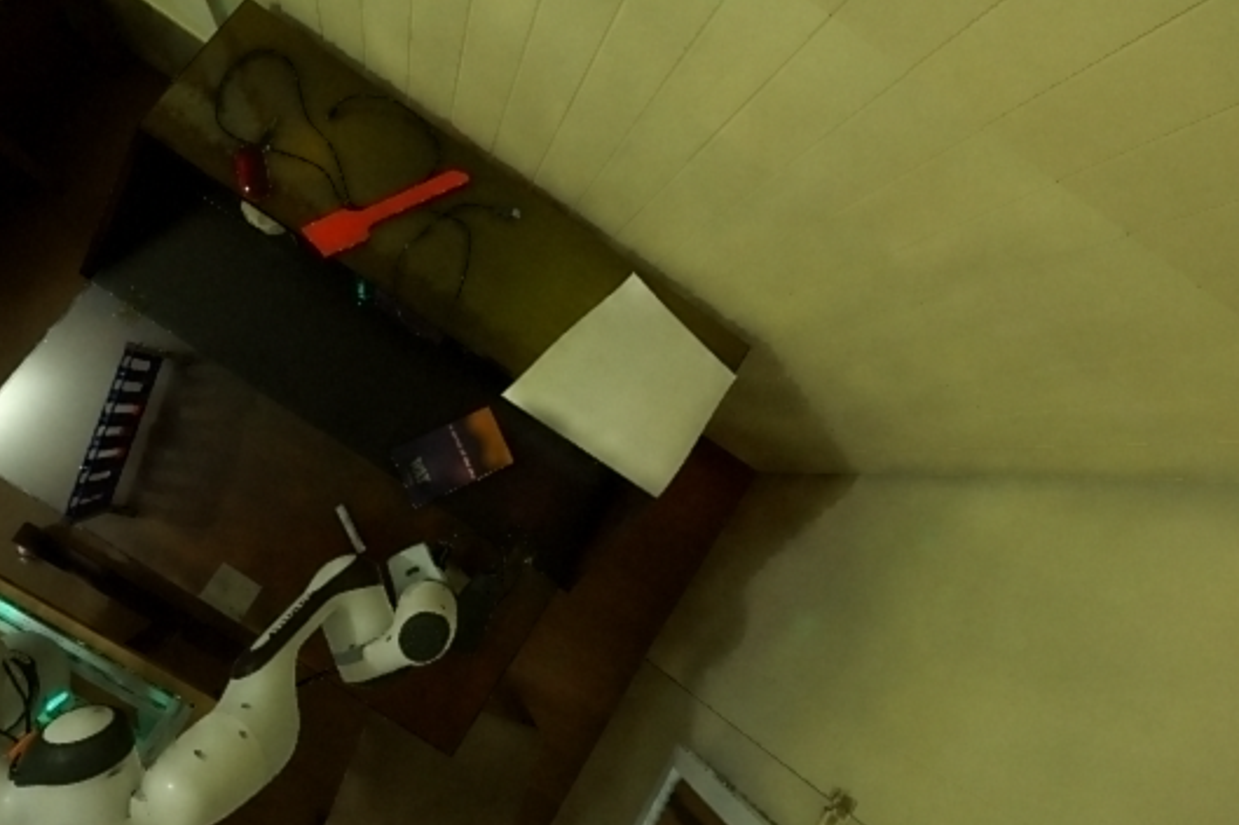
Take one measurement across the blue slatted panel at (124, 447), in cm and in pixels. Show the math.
True size: about 27.2 cm
Edges: (99, 515), (161, 349)
Apparent size = sqrt((161 - 99)^2 + (515 - 349)^2) = 177 px
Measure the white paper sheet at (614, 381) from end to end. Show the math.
True size: about 28.2 cm
Edges: (567, 333), (687, 456)
Apparent size = sqrt((687 - 567)^2 + (456 - 333)^2) = 172 px
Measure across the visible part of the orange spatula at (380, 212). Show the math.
True size: about 26.4 cm
Edges: (311, 243), (468, 175)
Apparent size = sqrt((468 - 311)^2 + (243 - 175)^2) = 171 px
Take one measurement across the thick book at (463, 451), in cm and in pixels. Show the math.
True size: about 18.4 cm
Edges: (403, 479), (500, 435)
Apparent size = sqrt((500 - 403)^2 + (479 - 435)^2) = 107 px
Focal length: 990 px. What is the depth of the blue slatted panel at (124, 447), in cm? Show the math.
Distance from the camera = focal length * true size / apparent size = 990 * 27.2 / 177 = 152.1 cm
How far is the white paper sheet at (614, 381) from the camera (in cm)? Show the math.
Distance from the camera = focal length * true size / apparent size = 990 * 28.2 / 172 = 162.3 cm
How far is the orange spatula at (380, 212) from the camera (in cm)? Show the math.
Distance from the camera = focal length * true size / apparent size = 990 * 26.4 / 171 = 152.8 cm
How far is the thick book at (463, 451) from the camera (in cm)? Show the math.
Distance from the camera = focal length * true size / apparent size = 990 * 18.4 / 107 = 170.2 cm
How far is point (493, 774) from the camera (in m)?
2.021
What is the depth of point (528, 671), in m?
2.511
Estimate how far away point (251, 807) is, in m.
2.310
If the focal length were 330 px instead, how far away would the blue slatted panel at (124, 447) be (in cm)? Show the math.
Distance from the camera = focal length * true size / apparent size = 330 * 27.2 / 177 = 50.7 cm
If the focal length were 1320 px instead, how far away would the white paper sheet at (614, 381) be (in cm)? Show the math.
Distance from the camera = focal length * true size / apparent size = 1320 * 28.2 / 172 = 216.4 cm
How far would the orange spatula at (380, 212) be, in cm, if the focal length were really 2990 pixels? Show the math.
Distance from the camera = focal length * true size / apparent size = 2990 * 26.4 / 171 = 461.6 cm
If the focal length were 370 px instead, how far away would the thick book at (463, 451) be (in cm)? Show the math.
Distance from the camera = focal length * true size / apparent size = 370 * 18.4 / 107 = 63.6 cm
